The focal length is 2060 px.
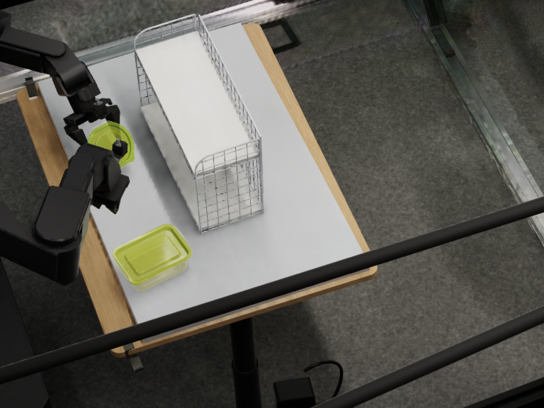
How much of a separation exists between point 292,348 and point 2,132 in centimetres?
105.7

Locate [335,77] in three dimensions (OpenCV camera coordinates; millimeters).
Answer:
(172, -343, 5598)

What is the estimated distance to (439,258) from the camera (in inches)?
204.69

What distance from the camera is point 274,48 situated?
5673mm

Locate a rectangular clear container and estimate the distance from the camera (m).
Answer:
[176, 268], 4.377 m

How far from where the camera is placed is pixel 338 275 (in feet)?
10.132

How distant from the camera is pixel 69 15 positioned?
5780 millimetres

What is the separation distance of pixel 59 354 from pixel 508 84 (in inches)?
109.36

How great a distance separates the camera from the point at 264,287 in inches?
120.69

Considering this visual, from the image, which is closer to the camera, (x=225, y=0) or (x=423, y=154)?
(x=423, y=154)

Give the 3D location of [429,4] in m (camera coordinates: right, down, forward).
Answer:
(0.426, -0.539, 5.569)

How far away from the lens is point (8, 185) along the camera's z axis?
5400 millimetres

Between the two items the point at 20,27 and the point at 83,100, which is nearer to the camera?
the point at 83,100

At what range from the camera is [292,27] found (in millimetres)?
5719

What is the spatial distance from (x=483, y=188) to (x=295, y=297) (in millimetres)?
1110

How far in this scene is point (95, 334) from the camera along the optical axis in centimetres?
509.1

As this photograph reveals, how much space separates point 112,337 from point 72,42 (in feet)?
9.151

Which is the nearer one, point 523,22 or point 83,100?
point 83,100
